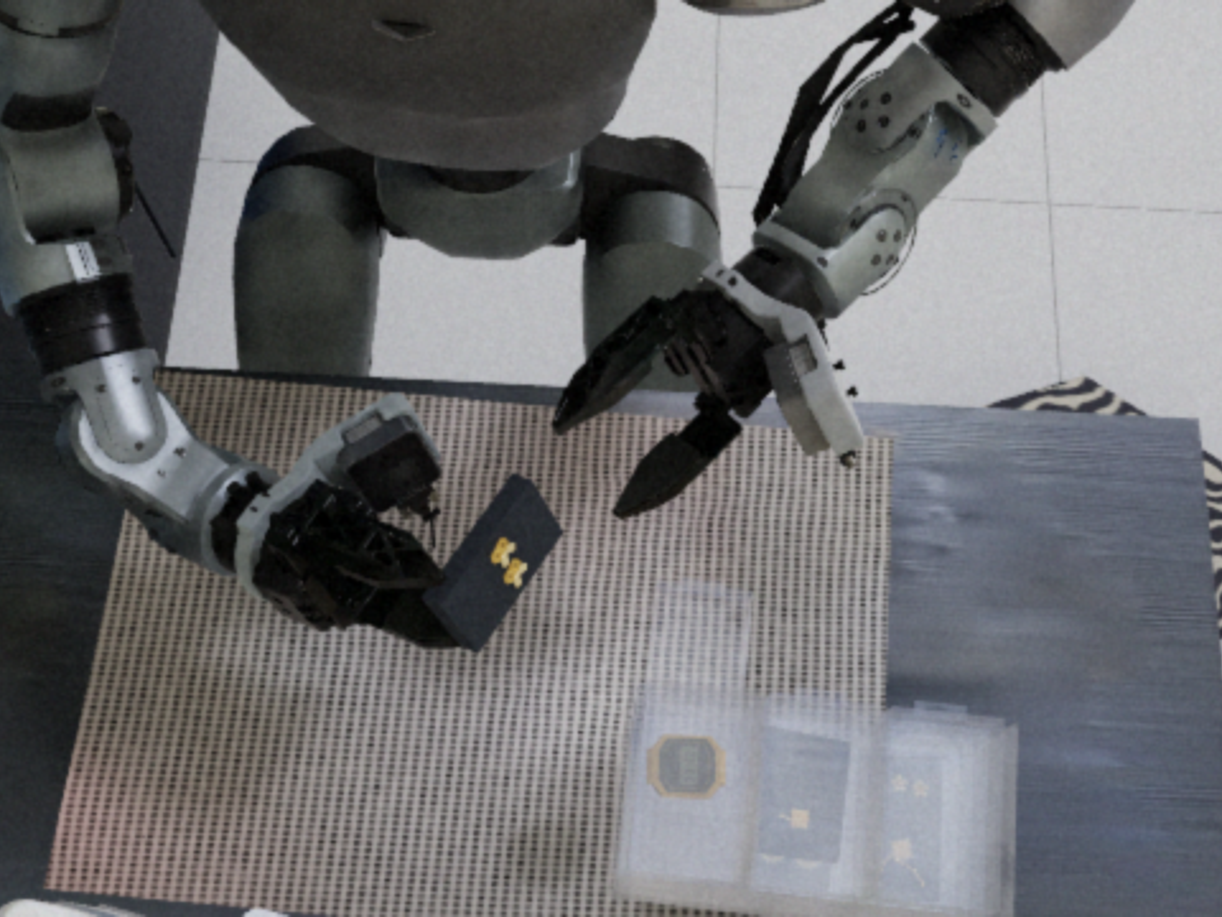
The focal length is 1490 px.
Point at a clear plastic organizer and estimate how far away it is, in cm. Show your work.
Position in the image: (785, 824)
Opposite edges: (624, 735), (1015, 780)
Apparent size = sqrt((1015 - 624)**2 + (780 - 735)**2) = 394 px
Real size ~ 18.5 cm
Distance = focal length * real size / apparent size = 1490 * 18.5 / 394 = 70.0 cm
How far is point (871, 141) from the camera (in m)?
0.72
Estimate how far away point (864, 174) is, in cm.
72.5
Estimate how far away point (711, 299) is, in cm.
71.7
